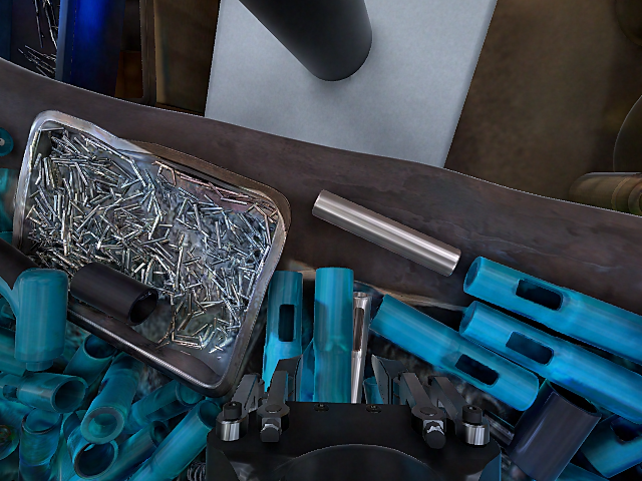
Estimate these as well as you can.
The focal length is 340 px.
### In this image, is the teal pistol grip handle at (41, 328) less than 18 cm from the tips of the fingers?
No.

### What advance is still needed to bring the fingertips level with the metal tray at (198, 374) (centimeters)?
Roughly 6.4 cm.

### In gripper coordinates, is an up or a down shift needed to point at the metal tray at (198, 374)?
Down.

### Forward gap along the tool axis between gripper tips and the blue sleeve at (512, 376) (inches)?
Roughly 0.3 in.

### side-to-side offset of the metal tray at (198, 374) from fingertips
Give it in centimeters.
Left by 11.6 cm.

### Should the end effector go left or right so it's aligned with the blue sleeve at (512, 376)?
Right.

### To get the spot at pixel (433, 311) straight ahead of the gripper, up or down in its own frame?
Up.

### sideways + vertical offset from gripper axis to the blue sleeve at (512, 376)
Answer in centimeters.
Right by 11.8 cm and down by 1.4 cm.

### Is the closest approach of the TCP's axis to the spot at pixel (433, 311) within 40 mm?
No.

